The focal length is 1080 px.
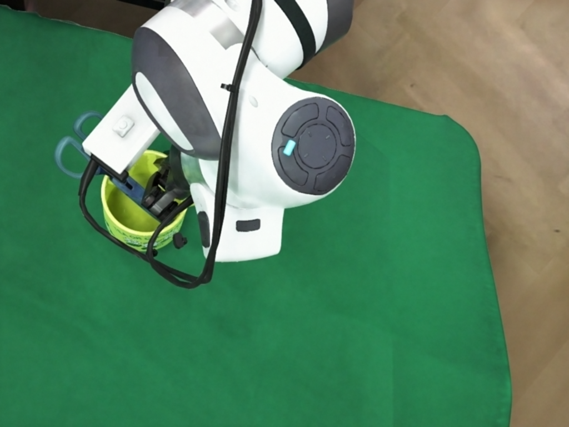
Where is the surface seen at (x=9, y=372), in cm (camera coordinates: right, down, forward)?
(-28.4, 16.4, 112.1)

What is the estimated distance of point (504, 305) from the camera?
2.02m

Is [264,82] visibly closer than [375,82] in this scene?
Yes

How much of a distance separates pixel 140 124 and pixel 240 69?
179 mm

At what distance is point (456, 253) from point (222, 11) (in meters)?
0.55

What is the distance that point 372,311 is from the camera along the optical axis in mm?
1187

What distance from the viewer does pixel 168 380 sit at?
1.14 metres

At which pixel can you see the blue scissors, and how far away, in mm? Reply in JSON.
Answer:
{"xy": [64, 140], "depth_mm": 994}

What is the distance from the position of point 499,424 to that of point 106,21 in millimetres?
1149

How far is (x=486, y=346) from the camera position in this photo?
3.948ft

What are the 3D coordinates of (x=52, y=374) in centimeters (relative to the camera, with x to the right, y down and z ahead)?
(-24.2, 16.8, 112.8)

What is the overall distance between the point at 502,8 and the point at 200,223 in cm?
140.6

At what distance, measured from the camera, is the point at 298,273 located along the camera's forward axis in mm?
1187

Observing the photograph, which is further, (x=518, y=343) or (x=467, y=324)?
(x=518, y=343)

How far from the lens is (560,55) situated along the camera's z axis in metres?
2.15

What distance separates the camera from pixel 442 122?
4.154ft

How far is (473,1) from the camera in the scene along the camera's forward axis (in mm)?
2139

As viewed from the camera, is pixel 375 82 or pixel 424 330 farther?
pixel 375 82
